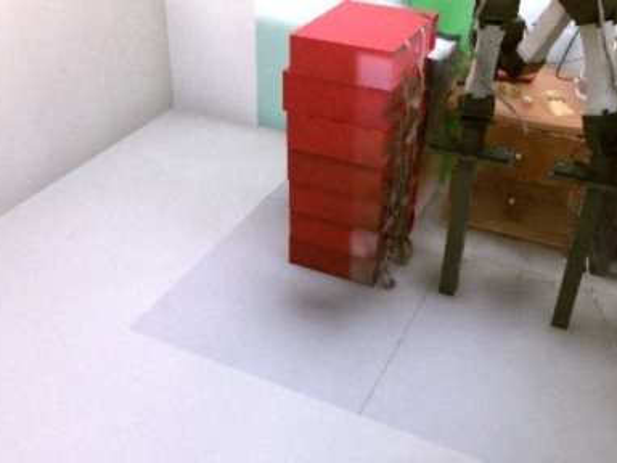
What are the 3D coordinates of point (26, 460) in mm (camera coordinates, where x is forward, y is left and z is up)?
(1501, 591, -480)

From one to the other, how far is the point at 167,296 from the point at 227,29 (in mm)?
1219

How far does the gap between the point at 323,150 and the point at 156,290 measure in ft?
2.01

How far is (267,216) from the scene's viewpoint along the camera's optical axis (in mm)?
2321

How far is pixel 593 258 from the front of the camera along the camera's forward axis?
2.06 m

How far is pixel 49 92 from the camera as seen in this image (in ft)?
7.71

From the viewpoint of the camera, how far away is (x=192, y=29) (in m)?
2.80

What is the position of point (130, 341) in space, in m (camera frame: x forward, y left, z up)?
(1.812, 0.449, -0.278)

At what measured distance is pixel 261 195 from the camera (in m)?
2.43

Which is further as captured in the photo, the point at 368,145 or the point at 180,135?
the point at 180,135

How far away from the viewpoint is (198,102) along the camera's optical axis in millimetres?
2965

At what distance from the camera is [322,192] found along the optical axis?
1.91 m

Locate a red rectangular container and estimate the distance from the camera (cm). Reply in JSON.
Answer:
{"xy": [335, 203], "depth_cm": 190.6}

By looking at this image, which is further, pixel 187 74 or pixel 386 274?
pixel 187 74

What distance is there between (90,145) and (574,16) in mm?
1729

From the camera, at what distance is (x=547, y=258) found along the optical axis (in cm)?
215.2

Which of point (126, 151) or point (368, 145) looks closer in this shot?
point (368, 145)

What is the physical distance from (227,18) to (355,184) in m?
1.19
